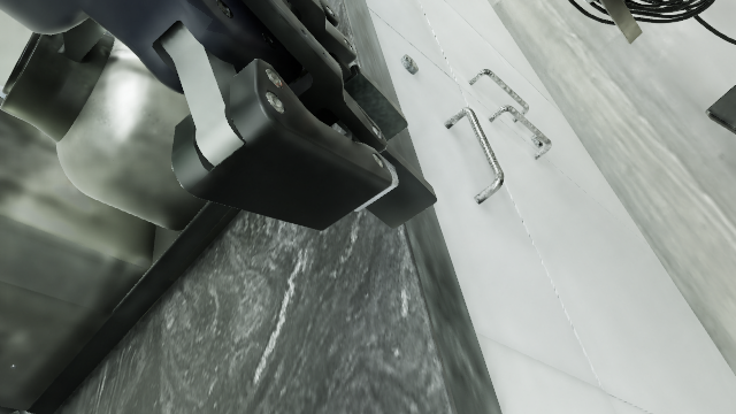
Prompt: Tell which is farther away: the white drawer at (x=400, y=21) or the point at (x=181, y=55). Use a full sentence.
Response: In terms of distance to the camera, between the white drawer at (x=400, y=21) and the point at (x=181, y=55) the larger belongs to the white drawer at (x=400, y=21).

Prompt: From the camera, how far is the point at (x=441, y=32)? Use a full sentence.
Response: Measured from the camera, the point at (x=441, y=32) is 0.795 m away.

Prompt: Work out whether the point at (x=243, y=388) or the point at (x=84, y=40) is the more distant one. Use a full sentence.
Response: Of the point at (x=243, y=388) and the point at (x=84, y=40), the one with the larger depth is the point at (x=84, y=40).

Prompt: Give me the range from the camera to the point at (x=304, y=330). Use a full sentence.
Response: The point at (x=304, y=330) sits 0.329 m from the camera.

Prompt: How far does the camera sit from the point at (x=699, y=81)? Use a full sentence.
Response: The z-distance from the camera to the point at (x=699, y=81) is 1.161 m.

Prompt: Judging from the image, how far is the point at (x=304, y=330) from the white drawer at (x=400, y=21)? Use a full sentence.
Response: The vector from the point at (x=304, y=330) to the white drawer at (x=400, y=21) has a length of 0.444 m.

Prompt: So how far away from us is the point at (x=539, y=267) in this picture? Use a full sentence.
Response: The distance from the camera to the point at (x=539, y=267) is 0.465 m.

